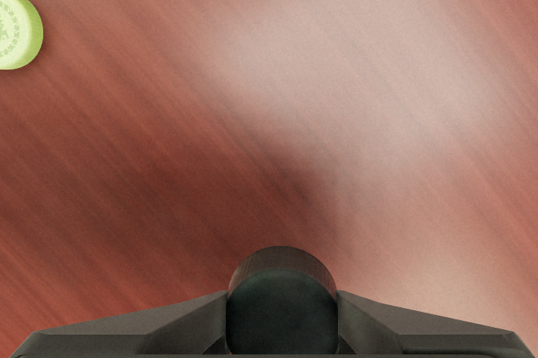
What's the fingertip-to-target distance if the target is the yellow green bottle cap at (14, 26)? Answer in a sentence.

The distance from the fingertips to the yellow green bottle cap at (14, 26) is 14.6 cm.

